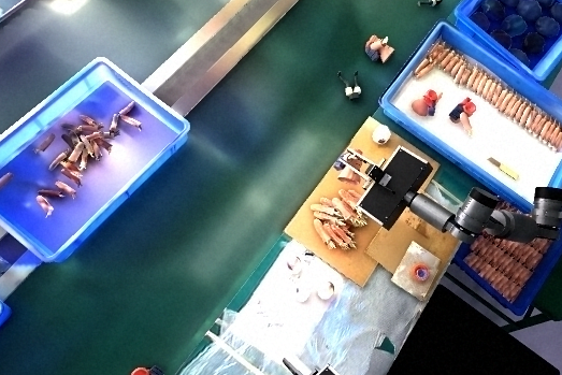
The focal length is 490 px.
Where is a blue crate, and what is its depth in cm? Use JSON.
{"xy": [98, 81], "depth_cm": 122.0}
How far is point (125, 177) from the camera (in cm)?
115.8
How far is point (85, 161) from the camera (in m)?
1.14
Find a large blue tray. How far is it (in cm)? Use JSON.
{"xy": [517, 81], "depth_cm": 141.5}
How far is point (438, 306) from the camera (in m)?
1.62
